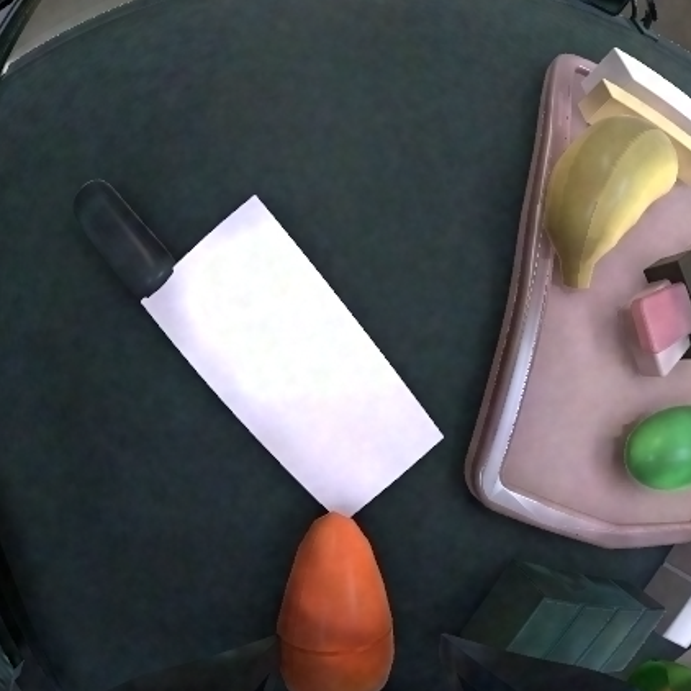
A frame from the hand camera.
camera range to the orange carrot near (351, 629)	0.087 m
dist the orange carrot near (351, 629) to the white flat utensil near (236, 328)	0.101 m
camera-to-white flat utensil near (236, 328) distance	0.115 m
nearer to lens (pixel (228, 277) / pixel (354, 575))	Pixel (354, 575)
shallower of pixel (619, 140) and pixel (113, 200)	Pixel (619, 140)
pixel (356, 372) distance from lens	0.118 m
